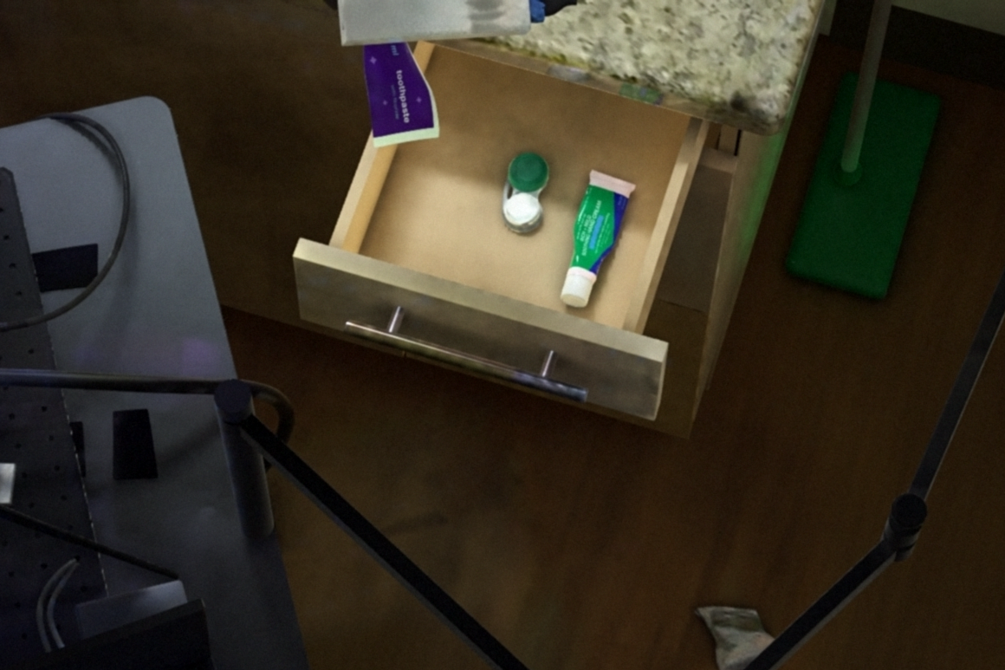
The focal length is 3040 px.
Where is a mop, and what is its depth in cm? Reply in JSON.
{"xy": [856, 241], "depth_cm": 321.4}
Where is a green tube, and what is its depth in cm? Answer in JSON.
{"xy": [597, 217], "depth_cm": 246.7}
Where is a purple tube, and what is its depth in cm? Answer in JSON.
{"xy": [398, 77], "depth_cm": 227.3}
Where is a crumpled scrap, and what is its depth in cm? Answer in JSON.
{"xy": [734, 641], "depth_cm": 304.0}
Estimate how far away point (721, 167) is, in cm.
252.4
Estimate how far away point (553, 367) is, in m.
2.361
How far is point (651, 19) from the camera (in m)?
2.394
